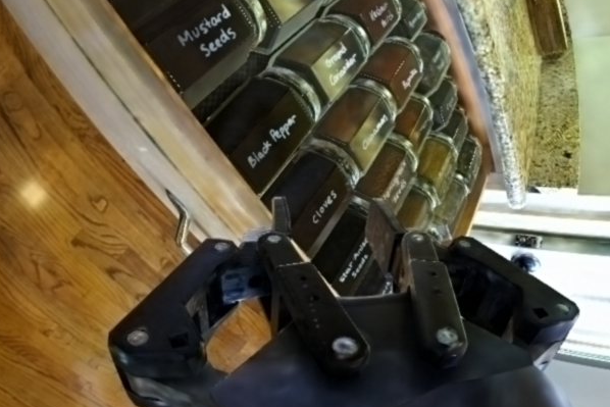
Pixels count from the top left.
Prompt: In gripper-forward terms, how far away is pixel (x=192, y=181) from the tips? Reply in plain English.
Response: Something like 24 mm.

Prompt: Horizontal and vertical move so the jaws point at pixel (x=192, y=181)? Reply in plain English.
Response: Adjust 71 mm left and 9 mm up.

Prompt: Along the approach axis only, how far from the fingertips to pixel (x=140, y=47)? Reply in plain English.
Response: About 41 mm, forward only.

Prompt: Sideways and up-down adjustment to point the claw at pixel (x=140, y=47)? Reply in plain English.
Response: The offset is 103 mm left and 83 mm up.

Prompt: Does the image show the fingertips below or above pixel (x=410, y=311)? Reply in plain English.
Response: The fingertips appear above pixel (x=410, y=311) in the image.

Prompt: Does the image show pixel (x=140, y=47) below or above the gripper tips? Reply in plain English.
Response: In the image, pixel (x=140, y=47) is above the gripper tips.

